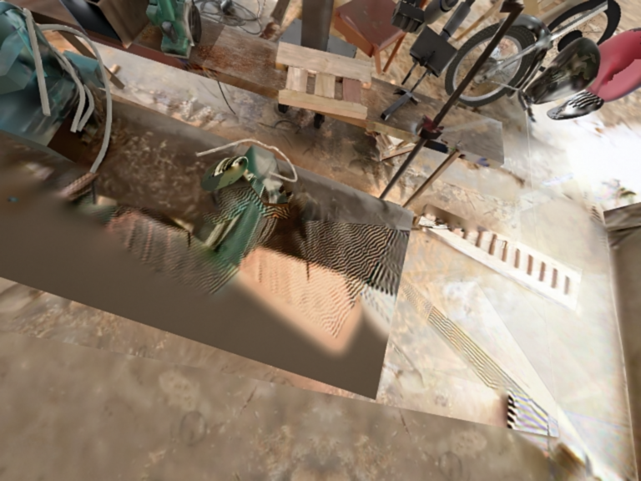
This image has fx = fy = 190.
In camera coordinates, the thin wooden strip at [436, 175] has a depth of 1078 millimetres.
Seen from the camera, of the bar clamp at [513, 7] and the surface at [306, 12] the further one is the surface at [306, 12].
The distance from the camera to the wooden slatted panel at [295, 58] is 914 millimetres.
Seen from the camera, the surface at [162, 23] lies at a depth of 801 millimetres.
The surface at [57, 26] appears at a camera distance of 541 millimetres.
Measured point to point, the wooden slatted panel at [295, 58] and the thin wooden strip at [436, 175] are 940 millimetres apart.
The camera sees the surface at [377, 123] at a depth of 928 millimetres.
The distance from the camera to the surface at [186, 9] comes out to 801 millimetres.
